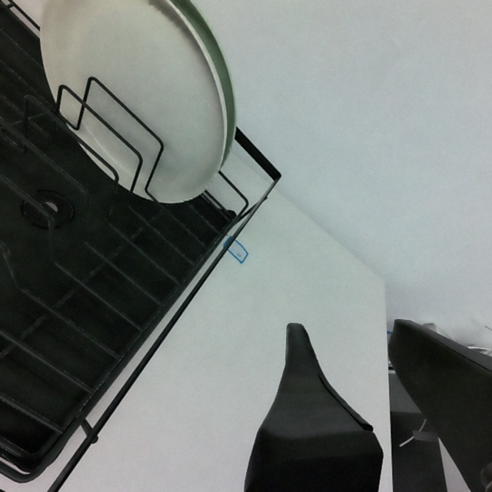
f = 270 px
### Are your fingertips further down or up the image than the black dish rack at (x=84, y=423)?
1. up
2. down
1

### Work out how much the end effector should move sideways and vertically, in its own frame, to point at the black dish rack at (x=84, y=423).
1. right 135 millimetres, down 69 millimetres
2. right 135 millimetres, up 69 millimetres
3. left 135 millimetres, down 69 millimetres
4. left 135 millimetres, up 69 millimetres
3

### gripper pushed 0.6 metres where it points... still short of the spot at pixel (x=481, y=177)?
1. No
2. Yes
1

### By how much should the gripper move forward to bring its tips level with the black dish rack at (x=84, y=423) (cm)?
2.2 centimetres

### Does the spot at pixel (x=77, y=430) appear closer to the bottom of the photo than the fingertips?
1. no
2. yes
2

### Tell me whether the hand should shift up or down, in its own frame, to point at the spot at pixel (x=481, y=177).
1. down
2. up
2

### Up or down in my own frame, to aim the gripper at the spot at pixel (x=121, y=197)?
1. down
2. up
2

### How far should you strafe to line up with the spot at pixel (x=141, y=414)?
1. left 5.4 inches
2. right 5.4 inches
1

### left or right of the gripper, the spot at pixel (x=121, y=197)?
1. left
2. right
1

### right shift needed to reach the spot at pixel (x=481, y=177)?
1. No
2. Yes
2

